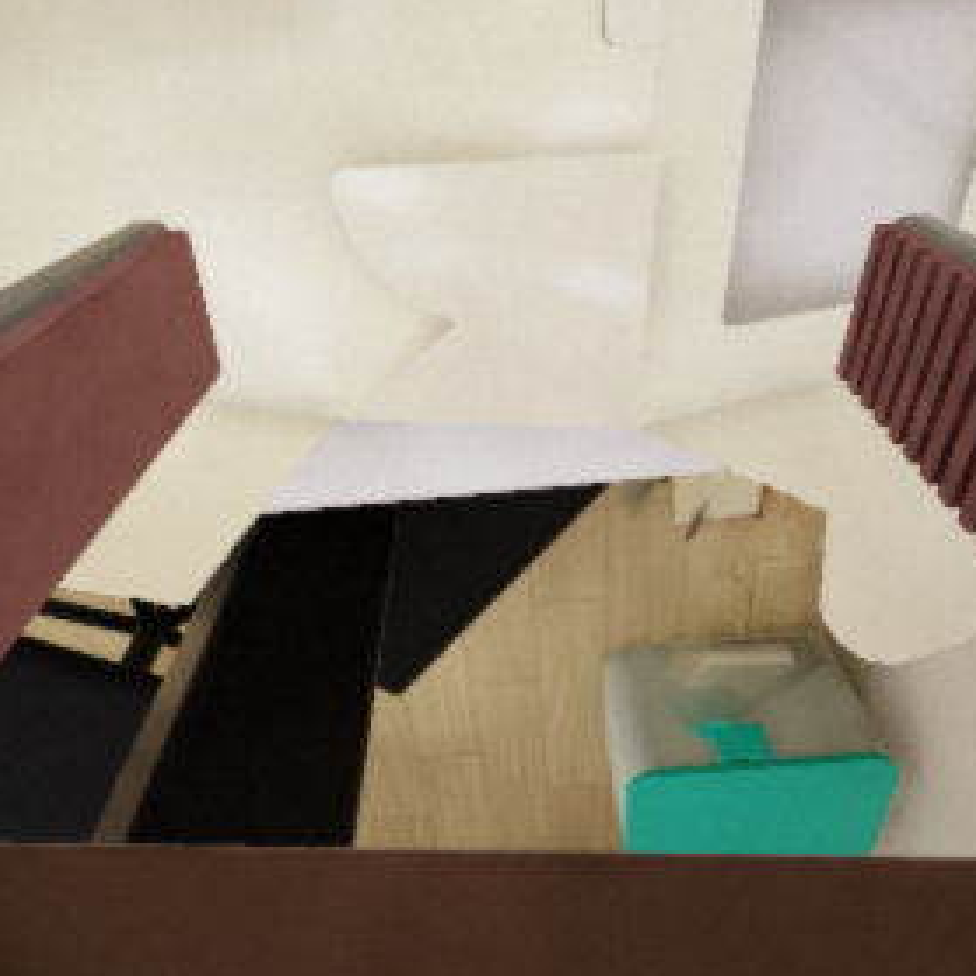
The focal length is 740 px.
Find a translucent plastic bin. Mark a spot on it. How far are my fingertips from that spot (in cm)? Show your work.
Where the fingertips would meet: pixel (524, 266), depth ≈ 10.6 cm
Translucent plastic bin: pixel (785, 673), depth ≈ 142.1 cm
Forward = object depth - fingertip depth = 142.1 - 10.6 = 131.5 cm
Right of the fingertips ≈ 55.3 cm
Down from the fingertips ≈ 39.3 cm
Total distance = √(forward² + right² + down²) = √(131.5² + 55.3² + 39.3²) = 148.0 cm
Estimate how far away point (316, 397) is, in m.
0.21
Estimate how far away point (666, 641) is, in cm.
151.8
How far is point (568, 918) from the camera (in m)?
0.02
